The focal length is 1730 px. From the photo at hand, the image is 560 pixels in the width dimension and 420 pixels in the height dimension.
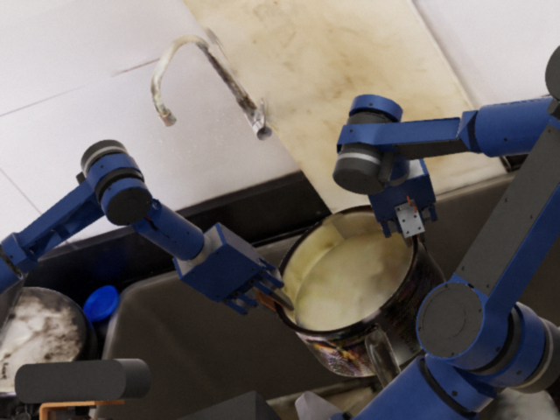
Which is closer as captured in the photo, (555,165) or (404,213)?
(555,165)

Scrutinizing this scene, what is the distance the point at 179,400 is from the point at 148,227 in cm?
75.5

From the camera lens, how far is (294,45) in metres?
2.397

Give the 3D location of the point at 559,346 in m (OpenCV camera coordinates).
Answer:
(0.300, 0.146, 1.854)

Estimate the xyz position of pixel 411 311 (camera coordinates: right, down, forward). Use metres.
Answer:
(0.175, 0.135, 2.298)

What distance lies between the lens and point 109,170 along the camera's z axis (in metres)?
2.142

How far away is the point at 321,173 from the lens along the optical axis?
8.422 ft

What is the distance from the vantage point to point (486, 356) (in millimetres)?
1768

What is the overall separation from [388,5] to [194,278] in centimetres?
45.3

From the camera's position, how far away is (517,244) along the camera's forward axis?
1.742 metres

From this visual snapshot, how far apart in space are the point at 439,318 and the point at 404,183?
41.5 centimetres

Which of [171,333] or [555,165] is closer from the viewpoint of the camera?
[555,165]

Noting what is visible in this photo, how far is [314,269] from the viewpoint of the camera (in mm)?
2444

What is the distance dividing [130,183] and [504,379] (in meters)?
0.565

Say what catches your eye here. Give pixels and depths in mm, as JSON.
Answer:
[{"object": "silver metal fixture", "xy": [262, 124], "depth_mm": 2471}, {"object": "blue lid", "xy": [94, 311], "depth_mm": 2786}]

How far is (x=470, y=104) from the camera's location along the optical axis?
2.434 metres

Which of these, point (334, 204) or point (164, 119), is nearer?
point (164, 119)

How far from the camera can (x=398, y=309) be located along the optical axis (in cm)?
228.3
